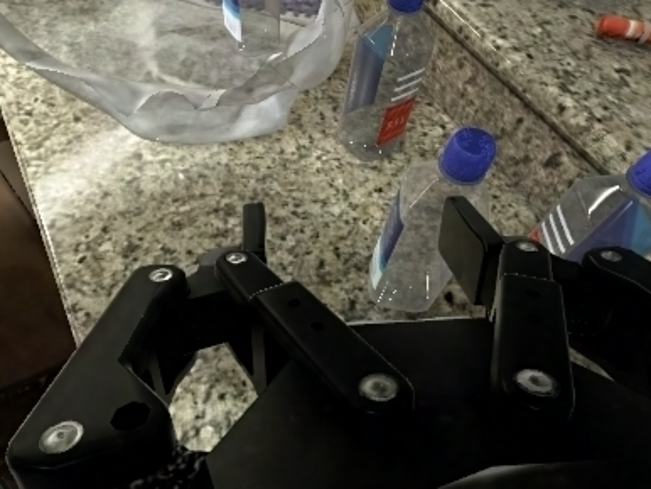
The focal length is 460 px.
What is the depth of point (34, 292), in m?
0.84
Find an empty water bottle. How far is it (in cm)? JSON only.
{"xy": [392, 54], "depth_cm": 40.3}
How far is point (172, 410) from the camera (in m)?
0.36
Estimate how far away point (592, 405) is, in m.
0.08
